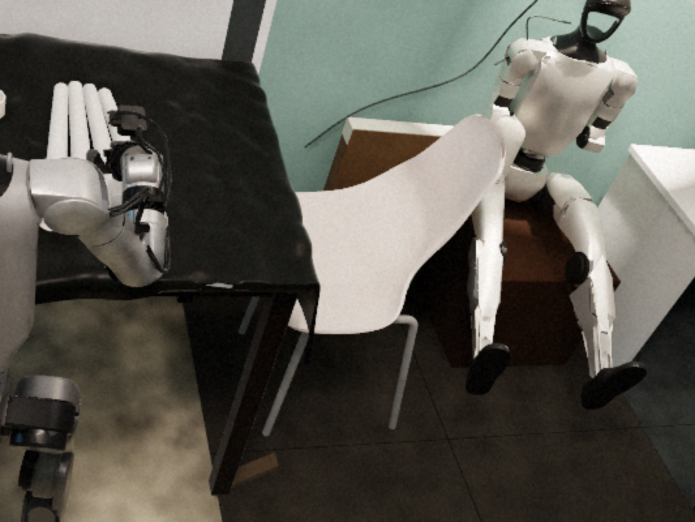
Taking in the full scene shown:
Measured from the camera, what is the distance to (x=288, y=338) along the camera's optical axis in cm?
246.4

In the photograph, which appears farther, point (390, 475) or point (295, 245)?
point (390, 475)

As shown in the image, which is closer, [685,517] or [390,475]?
[390,475]

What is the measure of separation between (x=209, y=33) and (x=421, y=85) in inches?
23.44

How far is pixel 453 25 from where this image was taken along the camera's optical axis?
2231mm

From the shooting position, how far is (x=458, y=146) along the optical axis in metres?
2.095

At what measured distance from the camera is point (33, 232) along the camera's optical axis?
1.019 m

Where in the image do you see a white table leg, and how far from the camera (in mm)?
(77, 119), 1657 mm

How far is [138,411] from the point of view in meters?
2.157

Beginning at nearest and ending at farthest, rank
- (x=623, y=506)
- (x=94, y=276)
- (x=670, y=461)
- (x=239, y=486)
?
1. (x=94, y=276)
2. (x=239, y=486)
3. (x=623, y=506)
4. (x=670, y=461)

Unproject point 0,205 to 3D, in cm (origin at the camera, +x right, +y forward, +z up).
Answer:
(-38.9, 97.8, 6.2)

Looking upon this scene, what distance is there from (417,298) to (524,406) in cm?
47.0

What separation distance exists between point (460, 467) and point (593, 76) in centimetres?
106.9

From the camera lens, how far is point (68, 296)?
140.1cm

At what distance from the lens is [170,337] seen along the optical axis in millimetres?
2360

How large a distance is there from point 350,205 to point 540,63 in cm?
60.7

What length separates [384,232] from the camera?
2.203 metres

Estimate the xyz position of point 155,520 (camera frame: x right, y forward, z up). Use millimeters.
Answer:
(-430, 1959, -580)
